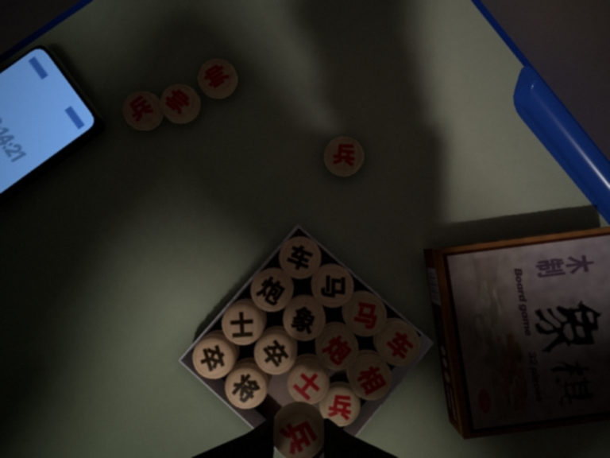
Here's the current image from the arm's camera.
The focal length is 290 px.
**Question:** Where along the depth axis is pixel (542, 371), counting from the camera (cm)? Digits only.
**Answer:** 17.6

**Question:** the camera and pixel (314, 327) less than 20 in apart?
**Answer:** yes

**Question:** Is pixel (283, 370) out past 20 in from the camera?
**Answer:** no

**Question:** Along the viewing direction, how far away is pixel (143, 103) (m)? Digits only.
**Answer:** 0.197

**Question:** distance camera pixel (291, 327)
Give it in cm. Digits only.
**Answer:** 17.8

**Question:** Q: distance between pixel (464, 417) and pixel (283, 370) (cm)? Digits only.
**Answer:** 11.2

